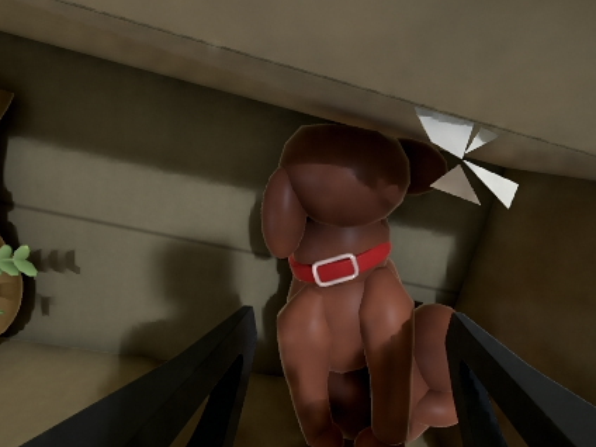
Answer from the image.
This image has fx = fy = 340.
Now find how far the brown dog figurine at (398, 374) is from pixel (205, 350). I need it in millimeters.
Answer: Roughly 71mm
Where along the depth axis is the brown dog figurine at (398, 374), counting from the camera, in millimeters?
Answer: Roughly 113mm
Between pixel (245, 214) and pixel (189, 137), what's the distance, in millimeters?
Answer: Roughly 42mm
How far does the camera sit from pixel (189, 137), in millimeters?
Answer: Roughly 163mm
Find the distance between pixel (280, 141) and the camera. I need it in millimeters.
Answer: Roughly 160mm
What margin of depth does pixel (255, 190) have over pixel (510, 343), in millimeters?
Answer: Roughly 44mm
